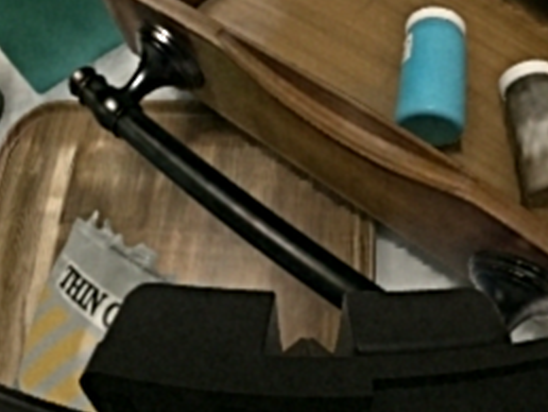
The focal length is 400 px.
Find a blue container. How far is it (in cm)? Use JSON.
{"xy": [434, 90], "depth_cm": 21.3}
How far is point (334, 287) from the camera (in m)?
0.163
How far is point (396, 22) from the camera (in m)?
0.290
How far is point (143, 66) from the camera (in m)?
0.214
